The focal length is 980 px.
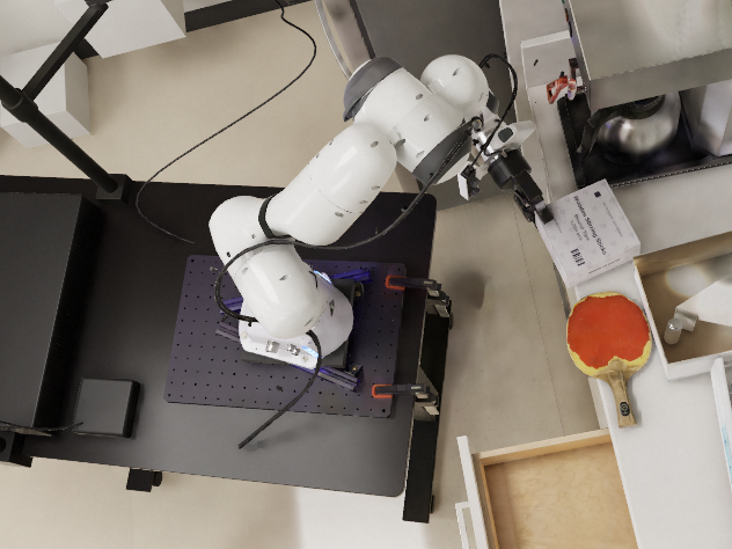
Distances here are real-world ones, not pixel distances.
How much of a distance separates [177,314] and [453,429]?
0.985 metres

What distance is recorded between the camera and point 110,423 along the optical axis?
1928 millimetres

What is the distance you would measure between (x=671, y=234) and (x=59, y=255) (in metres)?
1.206

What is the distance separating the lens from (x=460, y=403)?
2701mm

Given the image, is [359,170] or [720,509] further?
[720,509]

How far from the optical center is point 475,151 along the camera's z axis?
1.902 m

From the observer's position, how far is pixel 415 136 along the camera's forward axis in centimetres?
144.0

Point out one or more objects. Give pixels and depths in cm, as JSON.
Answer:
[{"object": "flat dark grey box", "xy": [97, 410], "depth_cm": 194.1}, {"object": "red paddle", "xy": [614, 357], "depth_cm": 178.2}, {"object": "white printed package", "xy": [594, 232], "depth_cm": 181.0}]

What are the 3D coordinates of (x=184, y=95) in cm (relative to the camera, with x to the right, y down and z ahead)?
(-59.3, -58.5, 322.5)

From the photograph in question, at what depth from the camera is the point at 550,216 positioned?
5.983 feet

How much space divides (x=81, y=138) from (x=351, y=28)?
161.9 cm

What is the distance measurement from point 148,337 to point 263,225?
614mm

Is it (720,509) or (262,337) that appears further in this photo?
(262,337)

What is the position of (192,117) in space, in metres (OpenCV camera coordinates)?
(-0.560, -0.508, 3.191)

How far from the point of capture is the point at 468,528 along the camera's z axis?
8.497ft

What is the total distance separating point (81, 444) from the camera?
1.968 meters

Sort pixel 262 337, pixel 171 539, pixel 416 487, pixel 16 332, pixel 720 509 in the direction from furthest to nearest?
pixel 171 539, pixel 416 487, pixel 16 332, pixel 262 337, pixel 720 509

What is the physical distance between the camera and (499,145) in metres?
1.865
